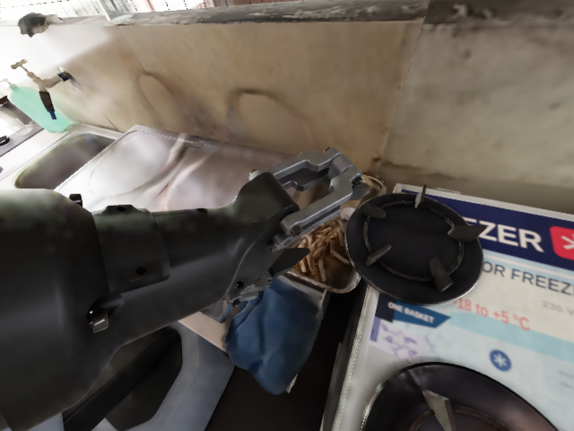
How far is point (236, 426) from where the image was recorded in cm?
88.3

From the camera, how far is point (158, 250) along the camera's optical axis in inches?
2.81

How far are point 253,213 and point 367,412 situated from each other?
302mm

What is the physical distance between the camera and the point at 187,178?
1.682ft

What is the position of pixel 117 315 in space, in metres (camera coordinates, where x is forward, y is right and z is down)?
(0.063, -0.051, 0.030)

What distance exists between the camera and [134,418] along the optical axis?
0.708 m

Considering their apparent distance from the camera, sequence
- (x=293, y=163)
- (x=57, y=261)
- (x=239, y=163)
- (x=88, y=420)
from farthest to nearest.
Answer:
(x=88, y=420) → (x=239, y=163) → (x=293, y=163) → (x=57, y=261)

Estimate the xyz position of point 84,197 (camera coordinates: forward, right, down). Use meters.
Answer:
(0.532, -0.515, -0.047)

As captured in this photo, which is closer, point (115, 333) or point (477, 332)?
point (115, 333)

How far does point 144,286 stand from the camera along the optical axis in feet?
0.223

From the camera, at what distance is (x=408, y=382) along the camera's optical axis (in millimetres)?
256

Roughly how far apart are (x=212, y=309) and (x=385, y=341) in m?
0.287

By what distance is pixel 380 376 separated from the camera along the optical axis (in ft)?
0.892

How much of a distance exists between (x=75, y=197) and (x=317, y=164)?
101mm

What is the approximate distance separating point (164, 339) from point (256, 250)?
0.914m

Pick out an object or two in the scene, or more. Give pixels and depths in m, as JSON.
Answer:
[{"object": "blue cloth", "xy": [289, 318], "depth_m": 0.399}, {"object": "stove grate", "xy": [460, 231], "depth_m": 0.314}, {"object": "tap", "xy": [54, 78], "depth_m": 0.692}, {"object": "fries", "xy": [321, 241], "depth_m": 0.447}]

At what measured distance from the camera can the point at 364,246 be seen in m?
0.365

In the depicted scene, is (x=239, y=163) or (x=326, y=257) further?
(x=239, y=163)
